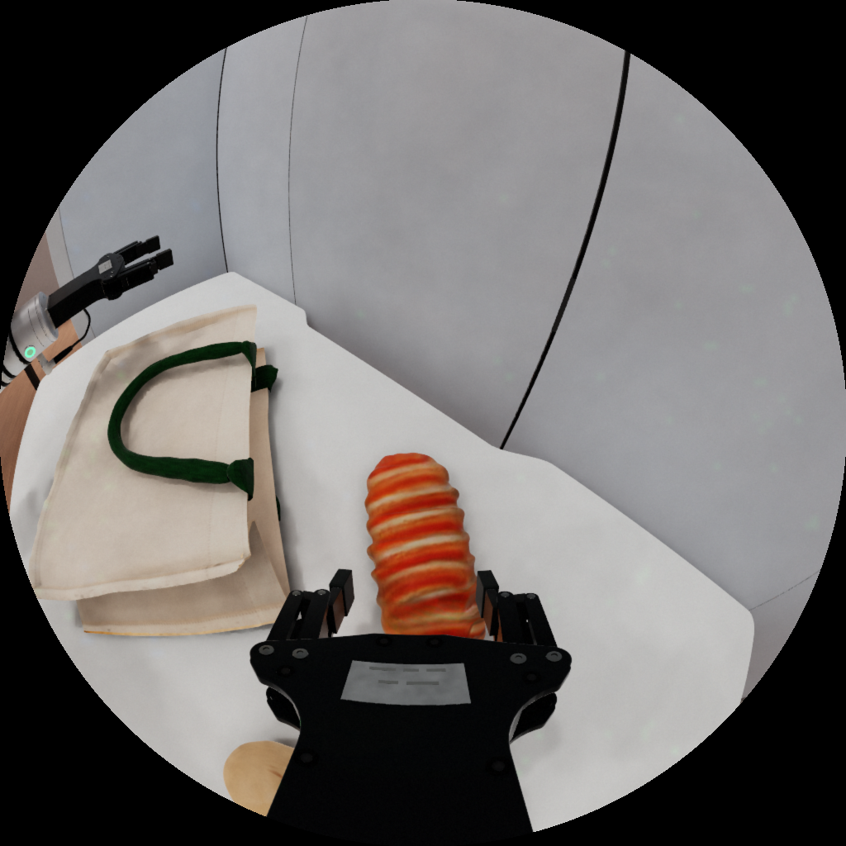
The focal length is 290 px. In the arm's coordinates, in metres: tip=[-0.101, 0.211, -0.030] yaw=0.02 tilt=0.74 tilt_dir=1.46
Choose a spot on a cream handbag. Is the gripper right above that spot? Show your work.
Cream handbag: pixel (182, 470)
Spot straight below the gripper: (410, 595)
Offset right in the image ~ -0.146 m
Offset up in the image ~ 0.043 m
Image right, in the arm's axes = (cos(yaw), sin(yaw)) = (cos(0.02), sin(0.02)) = (1.000, 0.020)
Image up, in the arm's axes = (-sin(yaw), cos(yaw)) = (-0.020, 1.000)
Move = offset right * image right + offset up * image up = -0.146 * (1.000, 0.020) + 0.043 * (-0.020, 1.000) = (-0.147, 0.040) m
New position = tip + move = (-0.101, 0.211) + (-0.147, 0.040) = (-0.248, 0.251) m
Distance to move = sqrt((-0.147)**2 + 0.040**2) = 0.152 m
Lined up (within 0.02 m)? 0.152 >= 0.02, so no
